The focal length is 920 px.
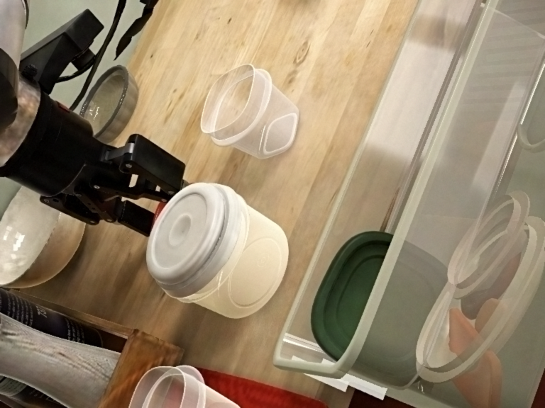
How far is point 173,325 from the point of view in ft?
2.61

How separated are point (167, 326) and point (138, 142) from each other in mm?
170

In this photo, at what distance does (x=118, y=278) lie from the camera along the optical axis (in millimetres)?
900

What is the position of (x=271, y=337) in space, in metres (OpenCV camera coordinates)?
(-0.001, 0.101, 0.693)

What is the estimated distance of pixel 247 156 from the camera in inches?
32.64

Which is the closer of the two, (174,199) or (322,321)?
(322,321)

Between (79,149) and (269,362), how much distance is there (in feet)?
0.75

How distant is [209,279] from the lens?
0.67 metres

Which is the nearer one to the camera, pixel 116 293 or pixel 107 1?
pixel 116 293

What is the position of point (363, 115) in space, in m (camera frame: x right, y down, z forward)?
(0.072, -0.071, 0.732)

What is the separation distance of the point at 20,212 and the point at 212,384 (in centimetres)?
43.1

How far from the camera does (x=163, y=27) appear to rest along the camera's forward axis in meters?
1.09

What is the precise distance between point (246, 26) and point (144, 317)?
12.44 inches

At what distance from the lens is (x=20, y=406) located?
818mm

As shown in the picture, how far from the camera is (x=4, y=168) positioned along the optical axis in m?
0.72

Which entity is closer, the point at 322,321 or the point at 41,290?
the point at 322,321

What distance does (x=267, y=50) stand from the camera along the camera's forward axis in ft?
2.91
